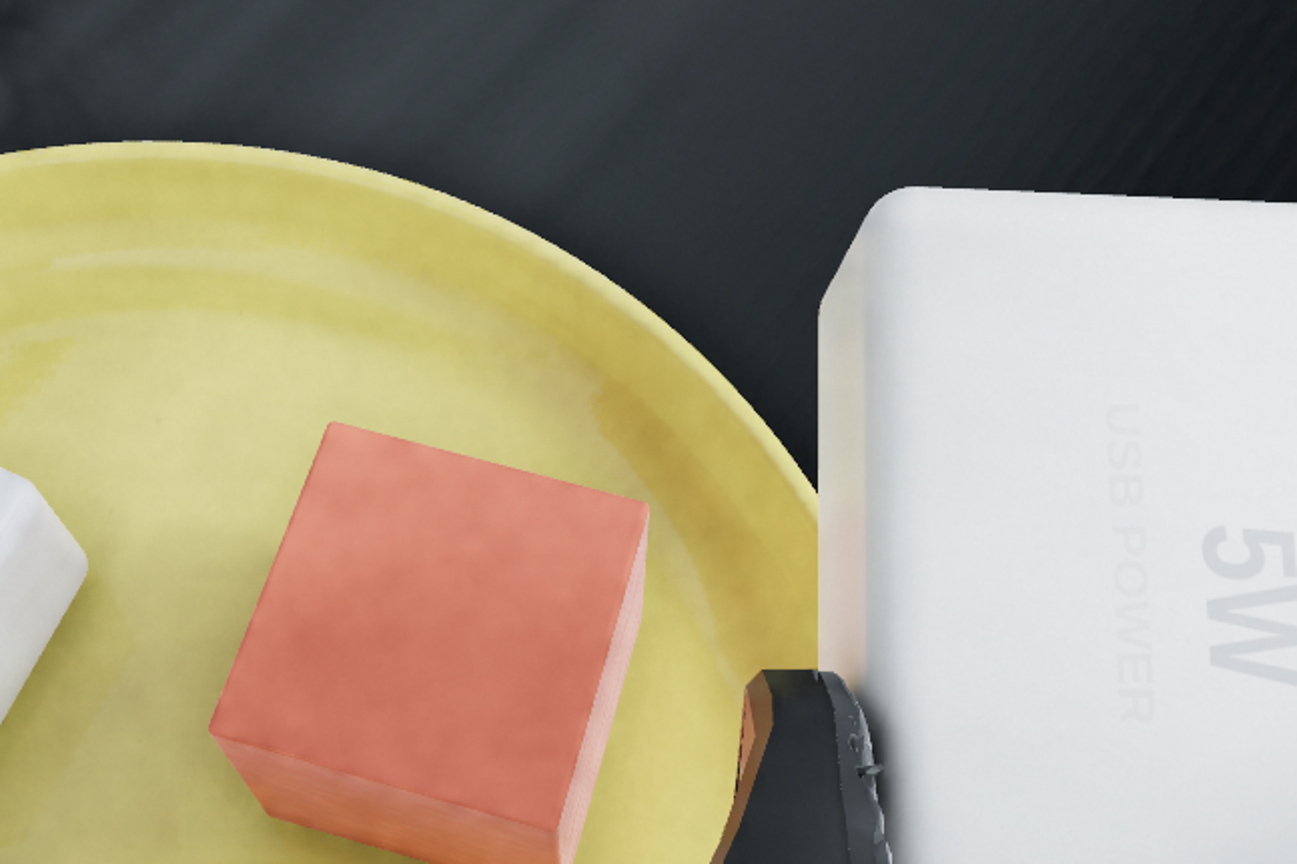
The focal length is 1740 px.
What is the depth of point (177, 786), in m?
0.201
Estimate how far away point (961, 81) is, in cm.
25.9
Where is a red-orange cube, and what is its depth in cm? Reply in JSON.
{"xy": [353, 686], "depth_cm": 17.0}
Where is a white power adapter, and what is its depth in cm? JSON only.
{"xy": [1227, 608], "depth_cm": 10.8}
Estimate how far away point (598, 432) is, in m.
0.221
